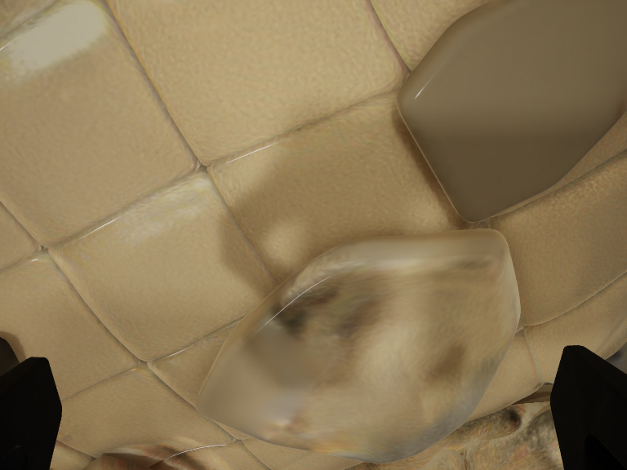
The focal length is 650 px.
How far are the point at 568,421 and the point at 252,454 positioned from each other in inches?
4.69

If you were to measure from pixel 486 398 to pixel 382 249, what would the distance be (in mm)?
76

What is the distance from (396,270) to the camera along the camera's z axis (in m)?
0.14

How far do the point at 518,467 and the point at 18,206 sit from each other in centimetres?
15.5

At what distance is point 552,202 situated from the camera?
0.495ft

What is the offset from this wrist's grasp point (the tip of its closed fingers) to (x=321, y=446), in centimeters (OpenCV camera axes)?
(0.4, 3.3, 6.4)

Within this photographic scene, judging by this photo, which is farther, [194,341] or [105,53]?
[194,341]

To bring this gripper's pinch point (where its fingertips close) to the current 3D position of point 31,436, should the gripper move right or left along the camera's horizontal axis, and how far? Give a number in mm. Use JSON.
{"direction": "left", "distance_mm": 44}

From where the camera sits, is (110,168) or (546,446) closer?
(110,168)

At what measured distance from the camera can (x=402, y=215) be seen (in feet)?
0.49

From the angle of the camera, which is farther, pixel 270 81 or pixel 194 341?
pixel 194 341

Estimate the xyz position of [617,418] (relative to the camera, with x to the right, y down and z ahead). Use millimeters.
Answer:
(43, 26, 92)

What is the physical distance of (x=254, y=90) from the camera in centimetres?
13.4

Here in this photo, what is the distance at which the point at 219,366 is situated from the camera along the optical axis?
160 millimetres

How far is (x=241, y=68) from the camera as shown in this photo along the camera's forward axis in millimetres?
132

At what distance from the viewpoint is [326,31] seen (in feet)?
0.41

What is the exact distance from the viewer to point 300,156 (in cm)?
14.1

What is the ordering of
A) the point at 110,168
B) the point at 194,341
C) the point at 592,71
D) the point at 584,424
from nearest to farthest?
the point at 584,424 → the point at 592,71 → the point at 110,168 → the point at 194,341

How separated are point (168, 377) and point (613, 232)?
4.79 inches

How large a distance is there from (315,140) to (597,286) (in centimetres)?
8.7

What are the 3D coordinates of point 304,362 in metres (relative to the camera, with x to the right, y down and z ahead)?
(-0.002, 0.031, 0.160)

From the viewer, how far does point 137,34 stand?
0.426 ft

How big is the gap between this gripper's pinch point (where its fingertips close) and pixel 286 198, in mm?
47

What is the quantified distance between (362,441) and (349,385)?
0.02m

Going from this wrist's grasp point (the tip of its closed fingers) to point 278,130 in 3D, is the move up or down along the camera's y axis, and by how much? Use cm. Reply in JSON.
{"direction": "up", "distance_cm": 4.7}

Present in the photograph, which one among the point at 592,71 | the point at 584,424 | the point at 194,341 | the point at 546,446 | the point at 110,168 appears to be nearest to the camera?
the point at 584,424

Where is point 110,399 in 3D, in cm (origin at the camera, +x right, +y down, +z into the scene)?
(-5.7, 4.6, 18.2)
